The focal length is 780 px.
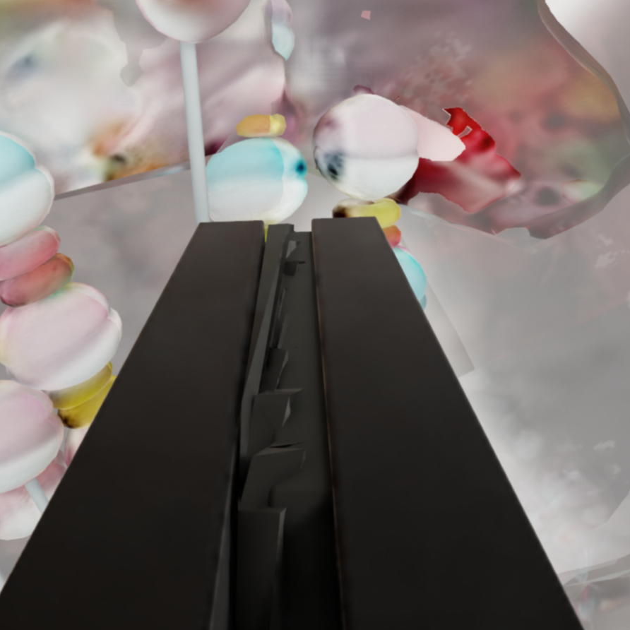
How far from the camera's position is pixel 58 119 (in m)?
0.186

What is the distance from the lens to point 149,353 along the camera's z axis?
1.90 inches

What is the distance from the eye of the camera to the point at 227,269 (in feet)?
0.207

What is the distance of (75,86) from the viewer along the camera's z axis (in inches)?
7.19

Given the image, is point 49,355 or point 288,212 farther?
point 288,212

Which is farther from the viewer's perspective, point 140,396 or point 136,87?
point 136,87

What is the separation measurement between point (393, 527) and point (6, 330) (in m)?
0.161

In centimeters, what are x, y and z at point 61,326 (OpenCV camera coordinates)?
(-5.7, 0.3, 17.5)

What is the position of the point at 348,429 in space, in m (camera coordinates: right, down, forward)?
(0.002, 0.006, 0.039)

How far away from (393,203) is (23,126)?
0.096 m

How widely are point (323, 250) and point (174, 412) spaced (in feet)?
0.097

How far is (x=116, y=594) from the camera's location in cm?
2.9

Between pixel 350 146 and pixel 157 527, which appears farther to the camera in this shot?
pixel 350 146

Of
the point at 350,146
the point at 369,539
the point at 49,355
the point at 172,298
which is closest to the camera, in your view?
the point at 369,539

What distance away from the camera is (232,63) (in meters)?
0.186

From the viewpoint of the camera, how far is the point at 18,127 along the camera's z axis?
0.612 ft

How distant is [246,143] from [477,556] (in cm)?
18.0

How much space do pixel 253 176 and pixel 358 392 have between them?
0.160 meters

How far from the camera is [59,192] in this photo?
20.0 cm

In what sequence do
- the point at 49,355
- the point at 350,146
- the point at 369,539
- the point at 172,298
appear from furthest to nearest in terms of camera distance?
the point at 350,146 → the point at 49,355 → the point at 172,298 → the point at 369,539

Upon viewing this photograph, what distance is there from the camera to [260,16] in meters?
0.181

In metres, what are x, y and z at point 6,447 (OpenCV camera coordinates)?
(-0.068, 0.029, 0.171)
